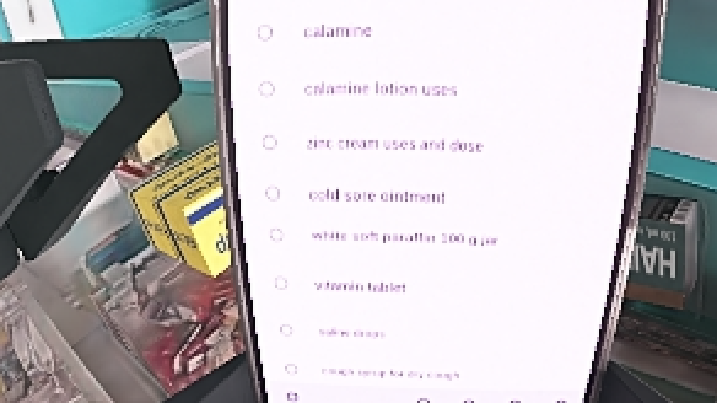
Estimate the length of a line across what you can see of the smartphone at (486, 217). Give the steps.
Real size ≈ 7.6 cm
Edges: (225, 217), (637, 217)
Apparent size = 637 - 225 = 412 px
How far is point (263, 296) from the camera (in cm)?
10.3
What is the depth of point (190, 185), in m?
0.46
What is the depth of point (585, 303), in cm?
10.2
